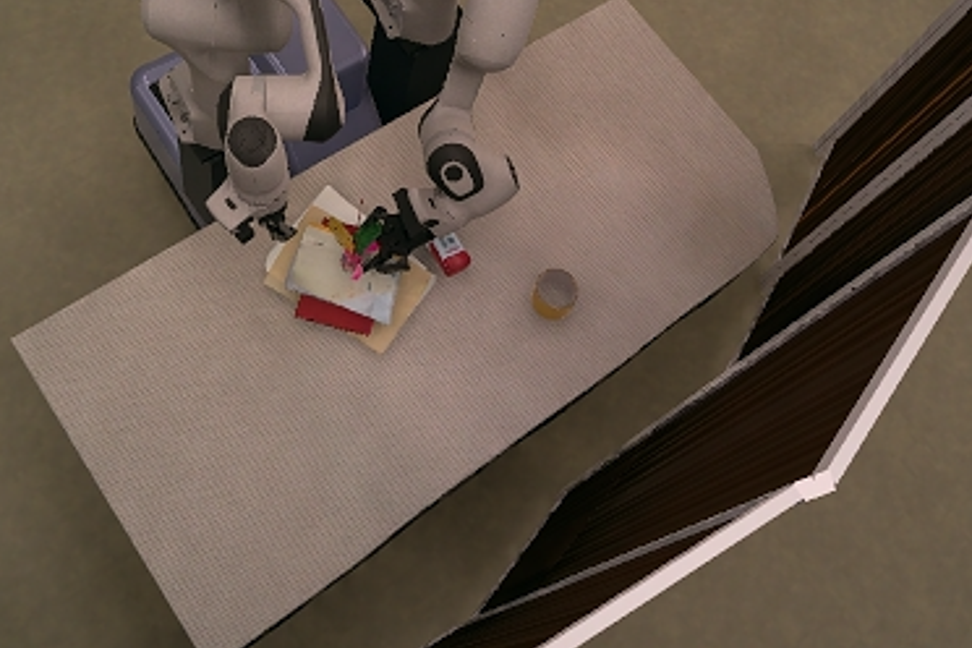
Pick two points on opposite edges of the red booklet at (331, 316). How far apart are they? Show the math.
True size ≈ 14.2 cm
Opposite edges: (298, 305), (370, 329)
Size in pixels = sqrt((370 - 298)^2 + (329 - 305)^2) = 76 px
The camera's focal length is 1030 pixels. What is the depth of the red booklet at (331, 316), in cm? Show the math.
Depth = focal length * true size / size in pixels = 1030 * 14.2 / 76 = 192.4 cm
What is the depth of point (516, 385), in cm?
193.1
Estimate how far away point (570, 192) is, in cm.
210.3
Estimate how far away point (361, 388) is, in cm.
189.2
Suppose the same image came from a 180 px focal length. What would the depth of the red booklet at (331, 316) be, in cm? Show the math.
Depth = focal length * true size / size in pixels = 180 * 14.2 / 76 = 33.6 cm
